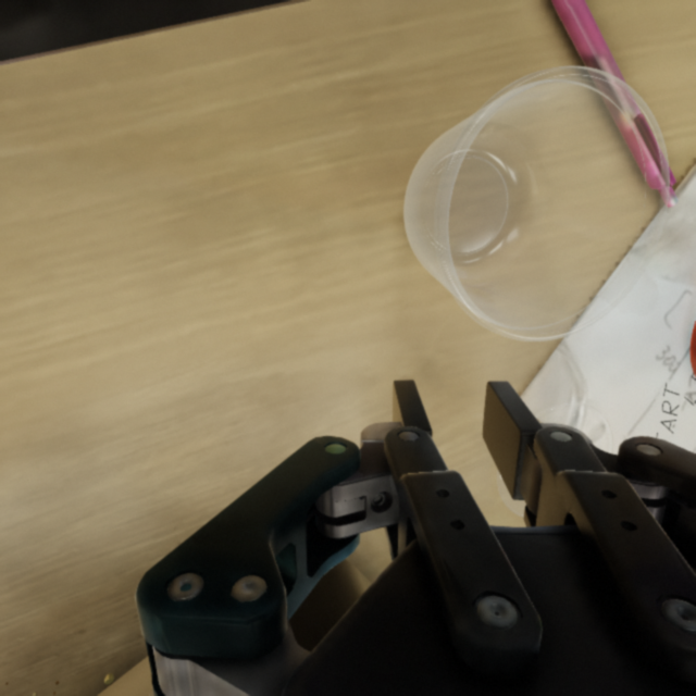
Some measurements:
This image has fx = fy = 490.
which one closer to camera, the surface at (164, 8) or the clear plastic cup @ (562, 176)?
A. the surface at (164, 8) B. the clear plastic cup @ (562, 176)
B. the clear plastic cup @ (562, 176)
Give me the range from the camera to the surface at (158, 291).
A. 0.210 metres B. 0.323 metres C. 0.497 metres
A. 0.210 metres
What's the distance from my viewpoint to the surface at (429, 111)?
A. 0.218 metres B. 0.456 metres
A. 0.218 metres
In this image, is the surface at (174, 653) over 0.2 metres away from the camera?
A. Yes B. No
B. No
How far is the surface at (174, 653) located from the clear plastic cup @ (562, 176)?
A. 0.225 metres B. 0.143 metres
A. 0.225 metres
